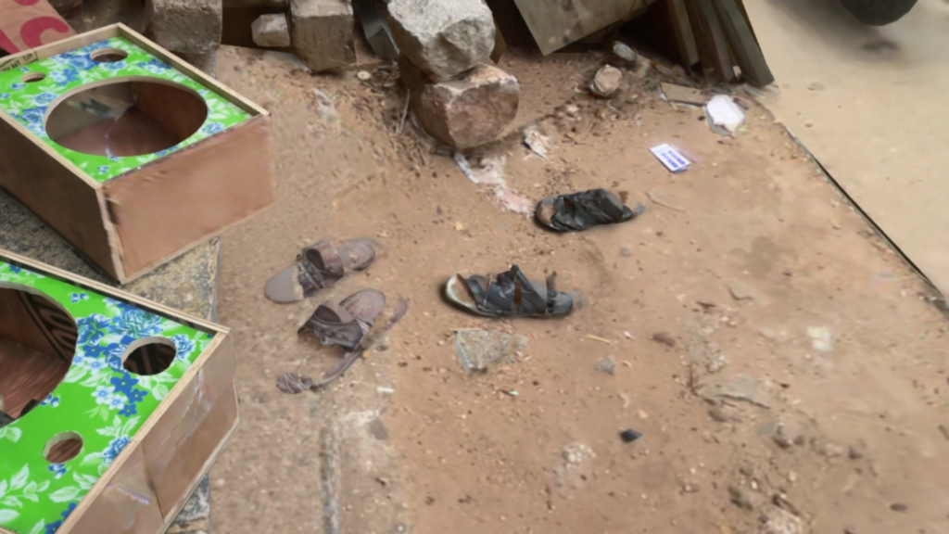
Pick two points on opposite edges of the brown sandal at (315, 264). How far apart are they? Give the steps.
Physical span ≈ 9.1 cm
Edges: (307, 249), (328, 287)
Span in the image = sqrt((328 - 307)^2 + (287 - 249)^2) = 43 px
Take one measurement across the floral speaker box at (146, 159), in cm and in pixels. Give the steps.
Physical span ≈ 47.9 cm
Edges: (23, 51), (227, 230)
Span in the image = sqrt((227 - 23)^2 + (230 - 51)^2) = 271 px
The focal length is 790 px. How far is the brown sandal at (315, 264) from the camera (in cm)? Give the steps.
Depth = focal length * physical span / span in the image = 790 * 9.1 / 43 = 167.2 cm
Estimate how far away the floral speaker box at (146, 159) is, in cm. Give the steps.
Depth = focal length * physical span / span in the image = 790 * 47.9 / 271 = 139.6 cm
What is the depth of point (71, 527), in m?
0.752
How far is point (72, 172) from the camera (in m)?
1.141
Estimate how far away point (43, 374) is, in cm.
109.5
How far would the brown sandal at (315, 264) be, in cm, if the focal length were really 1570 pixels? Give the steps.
Depth = focal length * physical span / span in the image = 1570 * 9.1 / 43 = 332.3 cm
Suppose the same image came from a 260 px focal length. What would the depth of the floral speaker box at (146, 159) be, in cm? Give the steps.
Depth = focal length * physical span / span in the image = 260 * 47.9 / 271 = 46.0 cm
